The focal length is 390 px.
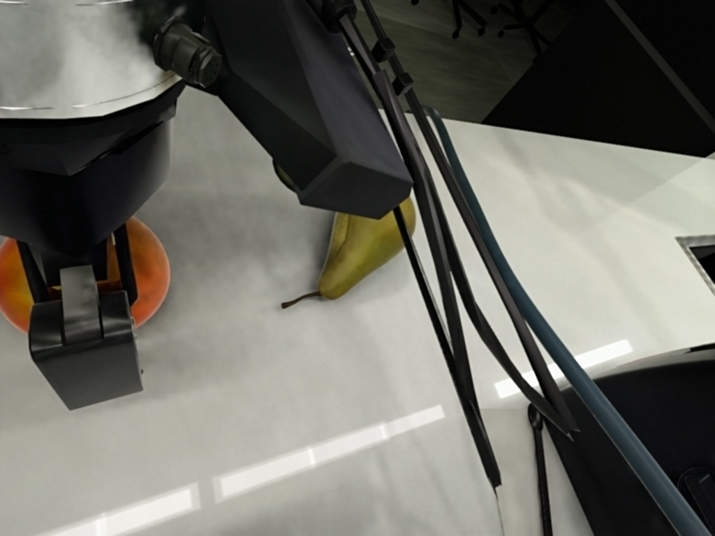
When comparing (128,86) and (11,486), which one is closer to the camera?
(128,86)

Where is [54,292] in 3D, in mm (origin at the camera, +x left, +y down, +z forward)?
(123, 10, 156)

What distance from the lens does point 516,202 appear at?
1.590ft

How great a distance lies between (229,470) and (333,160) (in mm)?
204

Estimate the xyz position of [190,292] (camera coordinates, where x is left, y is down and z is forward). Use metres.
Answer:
(0.114, 0.017, 0.263)

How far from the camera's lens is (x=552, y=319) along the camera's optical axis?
0.409 metres

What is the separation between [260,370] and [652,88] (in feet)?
5.652

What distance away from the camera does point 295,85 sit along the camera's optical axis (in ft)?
0.352

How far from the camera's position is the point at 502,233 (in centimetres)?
44.3

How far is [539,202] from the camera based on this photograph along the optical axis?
50.8cm

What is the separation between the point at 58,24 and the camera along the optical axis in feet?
0.207

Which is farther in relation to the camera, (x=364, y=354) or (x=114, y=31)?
(x=364, y=354)

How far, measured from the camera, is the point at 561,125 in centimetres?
166.0

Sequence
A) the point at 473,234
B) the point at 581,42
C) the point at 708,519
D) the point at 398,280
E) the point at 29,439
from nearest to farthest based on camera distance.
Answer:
the point at 473,234 < the point at 29,439 < the point at 708,519 < the point at 398,280 < the point at 581,42

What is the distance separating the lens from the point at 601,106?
4.978ft

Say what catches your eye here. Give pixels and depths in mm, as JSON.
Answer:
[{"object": "black coffee scoop", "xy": [546, 518], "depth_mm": 289}]

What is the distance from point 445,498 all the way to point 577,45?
1887mm
